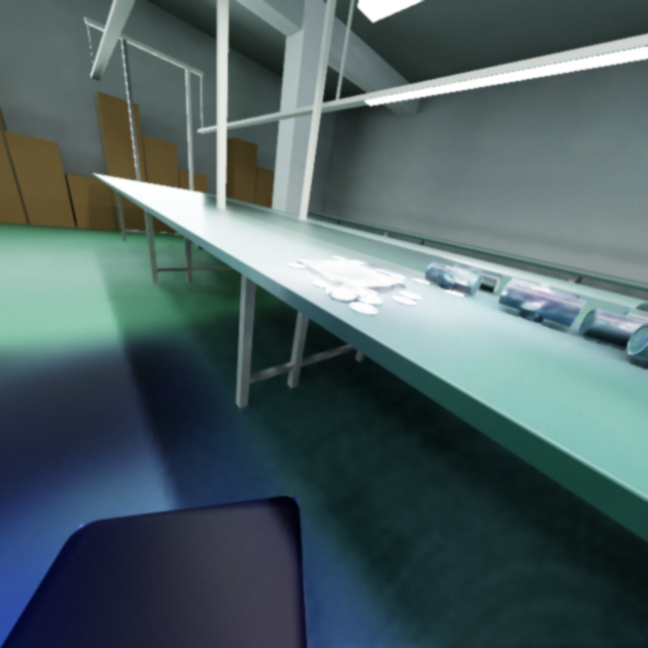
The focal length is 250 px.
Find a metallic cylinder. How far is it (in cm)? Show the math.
Position in the image: (560, 307)
Edge pixels: (537, 322), (545, 288)
Size in pixels = √((545 - 537)² + (322 - 288)²) = 35 px
Actual size ≈ 6.0 cm
Depth = focal length × actual size / size in pixels = 250 × 6.0 / 35 = 42.9 cm
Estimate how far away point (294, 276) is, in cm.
43.9
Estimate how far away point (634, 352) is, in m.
0.34
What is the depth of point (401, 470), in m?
1.03
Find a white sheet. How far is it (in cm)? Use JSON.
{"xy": [329, 269], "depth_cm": 49.1}
